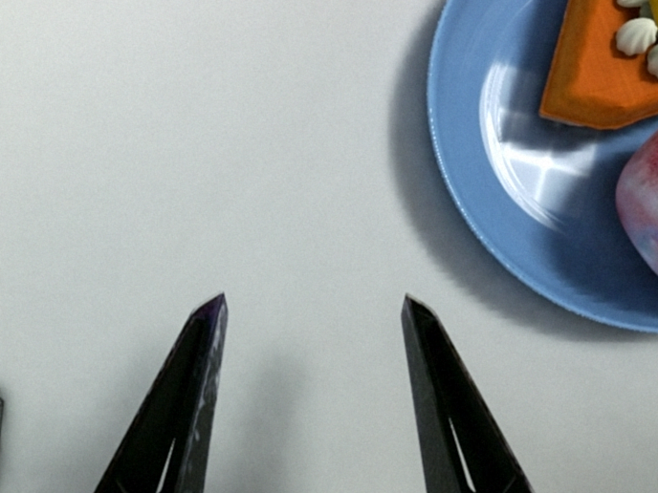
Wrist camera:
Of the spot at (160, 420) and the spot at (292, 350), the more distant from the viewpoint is the spot at (292, 350).
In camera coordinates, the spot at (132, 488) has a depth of 8.9 cm.
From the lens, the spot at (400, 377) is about 21.9 cm away.
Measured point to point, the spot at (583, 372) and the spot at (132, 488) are 20.4 cm apart.
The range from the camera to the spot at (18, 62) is 22.6 cm.
